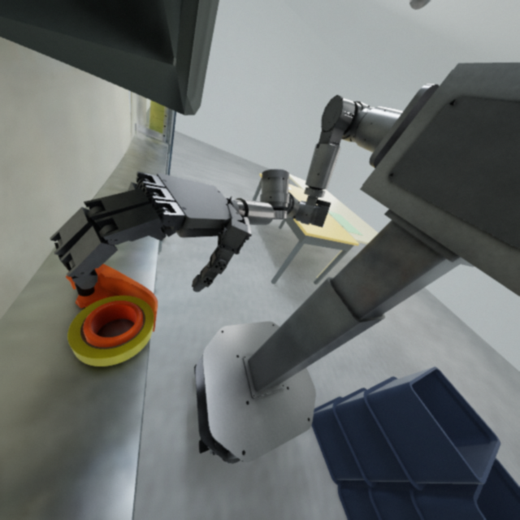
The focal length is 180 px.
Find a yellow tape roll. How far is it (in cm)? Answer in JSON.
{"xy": [76, 345], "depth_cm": 24.3}
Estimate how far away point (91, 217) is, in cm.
17.9
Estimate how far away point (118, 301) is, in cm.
29.5
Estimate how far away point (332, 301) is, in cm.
47.8
